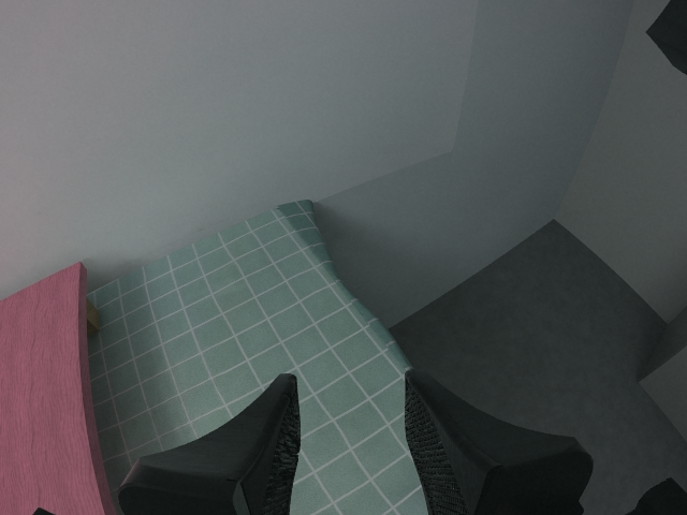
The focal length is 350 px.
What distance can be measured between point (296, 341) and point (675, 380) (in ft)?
4.63

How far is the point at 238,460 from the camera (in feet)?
0.18

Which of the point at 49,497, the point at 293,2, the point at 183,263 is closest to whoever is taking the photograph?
the point at 49,497

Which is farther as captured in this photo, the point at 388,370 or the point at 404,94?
the point at 404,94

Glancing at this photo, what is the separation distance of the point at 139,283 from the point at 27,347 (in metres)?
0.21

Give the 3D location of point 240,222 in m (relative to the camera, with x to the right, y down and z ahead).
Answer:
(-0.172, -0.059, 0.566)

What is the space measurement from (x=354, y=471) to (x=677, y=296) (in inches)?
70.23

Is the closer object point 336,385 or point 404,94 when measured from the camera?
point 336,385

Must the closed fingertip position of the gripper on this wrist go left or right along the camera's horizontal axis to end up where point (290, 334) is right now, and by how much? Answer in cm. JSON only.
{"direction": "left", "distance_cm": 7.0}

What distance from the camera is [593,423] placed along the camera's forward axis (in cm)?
95.9

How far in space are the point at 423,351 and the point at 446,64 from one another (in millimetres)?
954

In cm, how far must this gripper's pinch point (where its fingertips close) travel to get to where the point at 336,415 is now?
27.5

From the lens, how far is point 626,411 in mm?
963

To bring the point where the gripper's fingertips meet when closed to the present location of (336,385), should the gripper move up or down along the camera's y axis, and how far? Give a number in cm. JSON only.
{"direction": "down", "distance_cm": 10.0}

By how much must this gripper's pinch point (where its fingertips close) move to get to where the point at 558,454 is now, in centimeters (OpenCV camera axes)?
(3.3, -1.4, -7.1)

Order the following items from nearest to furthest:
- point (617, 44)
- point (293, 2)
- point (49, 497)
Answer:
point (49, 497) < point (293, 2) < point (617, 44)

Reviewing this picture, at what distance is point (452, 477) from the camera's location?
62 millimetres

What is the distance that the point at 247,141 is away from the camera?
0.48m

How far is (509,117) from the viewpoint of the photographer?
813 mm

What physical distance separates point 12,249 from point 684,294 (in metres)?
2.23

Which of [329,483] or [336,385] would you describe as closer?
[329,483]

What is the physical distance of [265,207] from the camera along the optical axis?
0.59m

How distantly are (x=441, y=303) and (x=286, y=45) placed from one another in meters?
1.15

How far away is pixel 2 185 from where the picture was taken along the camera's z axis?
0.29 meters

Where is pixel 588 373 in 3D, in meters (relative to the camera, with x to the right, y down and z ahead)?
(0.979, 0.465, 1.094)

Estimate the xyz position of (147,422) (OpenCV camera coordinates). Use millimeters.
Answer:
(-236, 198, 340)

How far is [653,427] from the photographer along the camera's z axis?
2.926 feet
